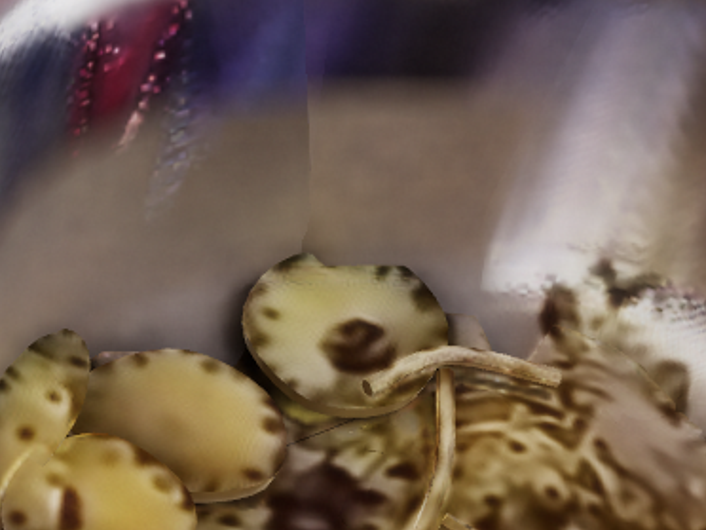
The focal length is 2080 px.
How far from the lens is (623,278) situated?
70.3 centimetres

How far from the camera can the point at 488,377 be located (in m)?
0.685

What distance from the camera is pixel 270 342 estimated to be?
0.666 metres

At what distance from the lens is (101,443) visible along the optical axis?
0.613 metres

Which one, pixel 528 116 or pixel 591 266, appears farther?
pixel 591 266

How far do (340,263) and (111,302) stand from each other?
79 millimetres

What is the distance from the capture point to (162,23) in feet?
1.958

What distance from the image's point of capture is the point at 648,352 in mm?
704

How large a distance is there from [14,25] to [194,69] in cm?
7.0

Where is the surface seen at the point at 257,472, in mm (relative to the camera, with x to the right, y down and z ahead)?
(-29, 63, 630)

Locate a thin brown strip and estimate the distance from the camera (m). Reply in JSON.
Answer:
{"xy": [454, 529], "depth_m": 0.634}

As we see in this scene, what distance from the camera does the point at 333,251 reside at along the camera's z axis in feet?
2.251

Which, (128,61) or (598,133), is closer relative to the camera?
(128,61)

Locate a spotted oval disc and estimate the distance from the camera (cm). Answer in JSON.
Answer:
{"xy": [355, 312], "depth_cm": 68.0}

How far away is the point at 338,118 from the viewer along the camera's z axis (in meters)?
0.643

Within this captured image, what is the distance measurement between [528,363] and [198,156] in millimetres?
129

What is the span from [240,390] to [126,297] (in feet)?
0.159

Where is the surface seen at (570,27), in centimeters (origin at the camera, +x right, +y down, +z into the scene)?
(6.5, -7.1, 62.8)

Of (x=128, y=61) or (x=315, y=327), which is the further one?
(x=315, y=327)
